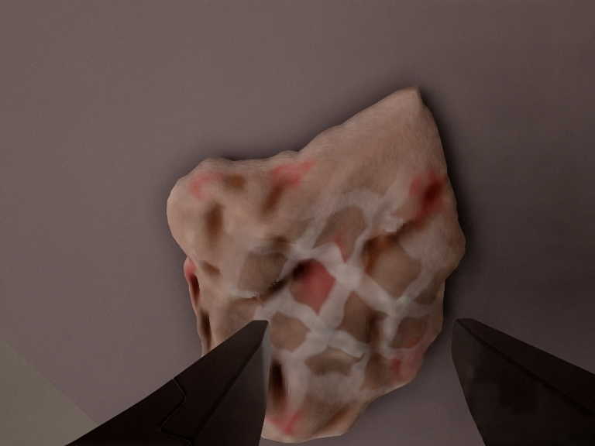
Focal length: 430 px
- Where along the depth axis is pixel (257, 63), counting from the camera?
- Roughly 13.3cm.
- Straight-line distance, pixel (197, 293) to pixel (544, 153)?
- I'd say 11.9cm.
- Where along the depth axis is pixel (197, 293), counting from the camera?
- Pixel (197, 293) sits about 13.7cm away.
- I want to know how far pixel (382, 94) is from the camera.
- 13.4cm.
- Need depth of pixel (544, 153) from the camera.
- About 13.9cm from the camera.
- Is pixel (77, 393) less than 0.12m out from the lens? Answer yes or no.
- No
